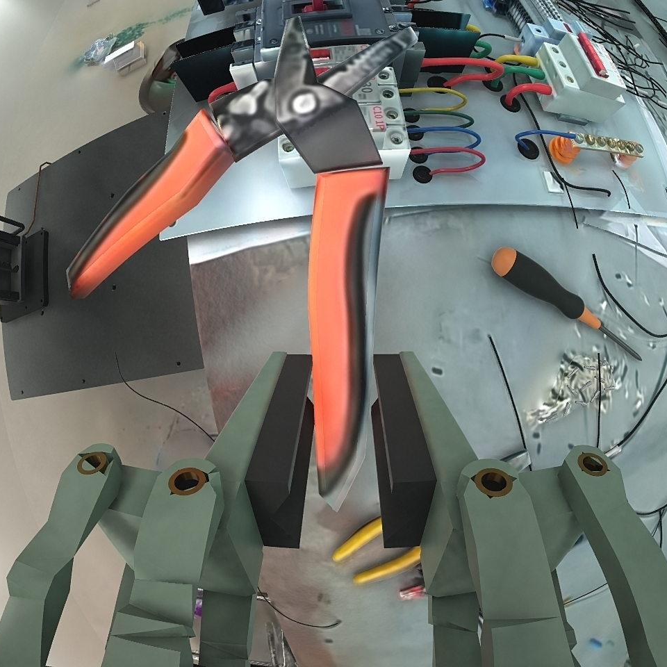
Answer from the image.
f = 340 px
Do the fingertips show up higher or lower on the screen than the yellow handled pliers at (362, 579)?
higher
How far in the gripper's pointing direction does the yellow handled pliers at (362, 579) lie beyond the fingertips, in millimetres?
45
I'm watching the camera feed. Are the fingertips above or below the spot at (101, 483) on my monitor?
above
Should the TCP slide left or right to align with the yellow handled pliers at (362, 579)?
right
